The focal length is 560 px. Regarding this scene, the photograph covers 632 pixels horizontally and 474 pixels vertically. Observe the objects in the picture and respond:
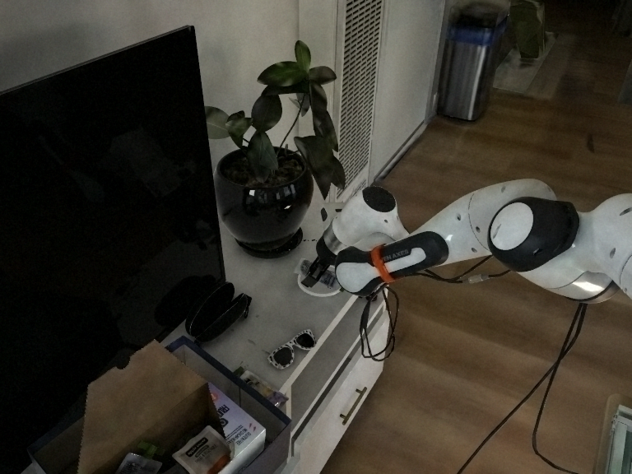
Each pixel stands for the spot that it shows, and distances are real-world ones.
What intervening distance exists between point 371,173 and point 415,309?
36.36 inches

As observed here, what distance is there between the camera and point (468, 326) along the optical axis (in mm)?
2088

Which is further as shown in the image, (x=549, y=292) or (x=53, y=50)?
(x=549, y=292)

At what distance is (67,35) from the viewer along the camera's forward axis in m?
1.014

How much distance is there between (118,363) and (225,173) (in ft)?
1.794

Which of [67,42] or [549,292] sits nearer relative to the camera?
[67,42]

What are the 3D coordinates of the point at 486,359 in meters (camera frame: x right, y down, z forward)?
(0.597, 0.427, 1.960)

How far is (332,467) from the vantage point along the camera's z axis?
1613mm

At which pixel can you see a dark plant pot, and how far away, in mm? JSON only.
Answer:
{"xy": [263, 211], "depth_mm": 1310}

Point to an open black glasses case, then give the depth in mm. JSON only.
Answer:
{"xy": [201, 322], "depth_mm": 1231}

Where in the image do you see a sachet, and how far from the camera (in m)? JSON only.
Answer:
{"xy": [145, 464], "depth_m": 0.883}

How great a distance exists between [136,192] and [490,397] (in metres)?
1.369

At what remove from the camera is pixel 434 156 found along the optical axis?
316.7 cm

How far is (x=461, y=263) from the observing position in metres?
2.389

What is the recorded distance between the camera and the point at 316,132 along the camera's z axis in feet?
4.344

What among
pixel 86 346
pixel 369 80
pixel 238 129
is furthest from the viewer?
pixel 369 80

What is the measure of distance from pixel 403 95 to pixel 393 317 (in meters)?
1.369

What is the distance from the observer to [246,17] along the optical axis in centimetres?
149.5

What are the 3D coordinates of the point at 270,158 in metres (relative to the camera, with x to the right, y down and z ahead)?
(-0.101, -0.174, 1.238)

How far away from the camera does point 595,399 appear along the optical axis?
1831 mm
